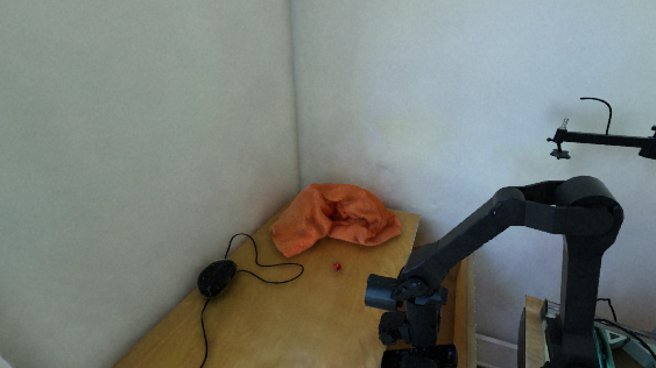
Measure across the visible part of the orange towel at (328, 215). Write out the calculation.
Physical size: about 36.0 cm
Edges: (272, 223), (385, 209)
Apparent size = sqrt((385 - 272)^2 + (223 - 209)^2) = 114 px
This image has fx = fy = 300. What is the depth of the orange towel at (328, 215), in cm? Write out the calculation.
Depth = focal length * physical size / apparent size = 300 * 36.0 / 114 = 94.7 cm
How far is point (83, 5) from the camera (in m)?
0.431
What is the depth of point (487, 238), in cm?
41.8
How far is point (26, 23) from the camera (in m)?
0.379
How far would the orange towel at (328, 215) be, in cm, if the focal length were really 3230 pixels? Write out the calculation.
Depth = focal length * physical size / apparent size = 3230 * 36.0 / 114 = 1020.0 cm
